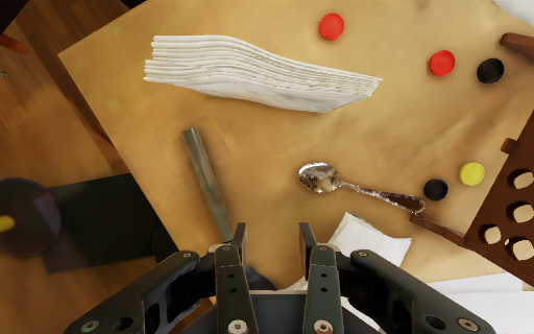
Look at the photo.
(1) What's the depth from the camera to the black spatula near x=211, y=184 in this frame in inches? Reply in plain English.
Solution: 13.3 inches.
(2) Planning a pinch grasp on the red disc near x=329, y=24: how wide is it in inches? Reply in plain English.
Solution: Somewhere near 1.2 inches.
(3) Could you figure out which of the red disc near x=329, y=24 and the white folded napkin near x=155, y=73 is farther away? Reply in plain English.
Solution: The red disc is further.
